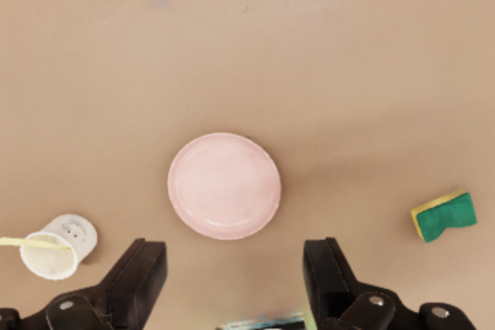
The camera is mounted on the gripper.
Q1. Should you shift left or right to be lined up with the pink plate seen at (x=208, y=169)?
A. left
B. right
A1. A

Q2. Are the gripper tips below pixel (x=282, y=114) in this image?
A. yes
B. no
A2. A

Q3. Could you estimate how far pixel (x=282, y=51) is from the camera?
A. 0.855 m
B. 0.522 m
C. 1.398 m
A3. B

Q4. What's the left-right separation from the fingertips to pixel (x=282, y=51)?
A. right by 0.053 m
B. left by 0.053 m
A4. A

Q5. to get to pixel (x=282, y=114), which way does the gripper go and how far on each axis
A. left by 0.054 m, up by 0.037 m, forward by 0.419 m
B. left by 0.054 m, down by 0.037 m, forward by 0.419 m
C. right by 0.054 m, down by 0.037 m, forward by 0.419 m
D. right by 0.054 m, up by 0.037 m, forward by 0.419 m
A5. D

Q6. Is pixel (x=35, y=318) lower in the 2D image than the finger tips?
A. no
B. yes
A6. B

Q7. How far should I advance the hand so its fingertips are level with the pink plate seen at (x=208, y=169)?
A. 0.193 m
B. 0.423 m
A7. B

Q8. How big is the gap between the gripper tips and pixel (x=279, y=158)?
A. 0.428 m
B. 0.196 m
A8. A

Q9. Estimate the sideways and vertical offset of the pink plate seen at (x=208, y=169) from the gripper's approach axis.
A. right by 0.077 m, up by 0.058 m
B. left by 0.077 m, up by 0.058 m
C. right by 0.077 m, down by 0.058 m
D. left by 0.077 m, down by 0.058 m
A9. D

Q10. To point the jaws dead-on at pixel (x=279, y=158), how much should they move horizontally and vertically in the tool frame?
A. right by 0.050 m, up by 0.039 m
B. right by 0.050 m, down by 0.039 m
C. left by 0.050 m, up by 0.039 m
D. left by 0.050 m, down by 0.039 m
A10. B

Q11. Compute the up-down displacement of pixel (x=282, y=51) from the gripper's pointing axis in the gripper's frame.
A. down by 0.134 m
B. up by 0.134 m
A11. B

